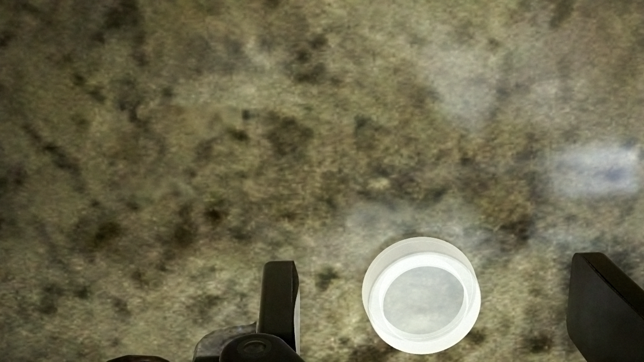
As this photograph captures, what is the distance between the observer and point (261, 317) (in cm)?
13.7

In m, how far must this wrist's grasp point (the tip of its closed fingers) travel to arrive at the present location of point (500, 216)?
0.031

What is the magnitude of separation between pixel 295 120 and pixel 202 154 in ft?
0.084

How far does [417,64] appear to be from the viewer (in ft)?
0.585

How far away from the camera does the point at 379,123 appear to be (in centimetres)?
18.2

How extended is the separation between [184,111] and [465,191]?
7.6 centimetres

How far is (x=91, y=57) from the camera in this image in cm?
17.5

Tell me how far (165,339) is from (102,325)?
18 millimetres

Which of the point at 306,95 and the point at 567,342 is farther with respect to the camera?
the point at 567,342

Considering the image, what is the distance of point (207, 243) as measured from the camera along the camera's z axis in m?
0.190

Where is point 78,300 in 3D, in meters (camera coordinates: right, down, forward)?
(-0.066, 0.033, 0.193)

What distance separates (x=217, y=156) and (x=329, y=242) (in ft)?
0.123

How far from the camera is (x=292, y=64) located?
17.7cm

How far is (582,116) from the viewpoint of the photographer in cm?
18.4

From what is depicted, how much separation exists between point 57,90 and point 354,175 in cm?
7.8

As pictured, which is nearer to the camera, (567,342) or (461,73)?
(461,73)

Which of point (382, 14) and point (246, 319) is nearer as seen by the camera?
point (382, 14)

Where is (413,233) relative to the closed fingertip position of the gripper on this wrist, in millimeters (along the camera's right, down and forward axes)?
(-2, -11, 17)

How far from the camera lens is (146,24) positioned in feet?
0.569

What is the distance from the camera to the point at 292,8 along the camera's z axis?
174 millimetres

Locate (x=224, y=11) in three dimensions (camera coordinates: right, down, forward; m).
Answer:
(-0.024, -0.041, 0.173)

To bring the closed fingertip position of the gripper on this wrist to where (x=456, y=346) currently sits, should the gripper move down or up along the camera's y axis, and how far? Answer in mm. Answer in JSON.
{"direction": "down", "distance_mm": 22}

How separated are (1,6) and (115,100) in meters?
0.034

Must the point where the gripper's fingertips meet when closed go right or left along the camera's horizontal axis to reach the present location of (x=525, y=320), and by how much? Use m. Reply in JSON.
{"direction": "right", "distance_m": 0.031}

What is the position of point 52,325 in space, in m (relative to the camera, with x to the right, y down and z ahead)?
(-0.074, 0.040, 0.195)
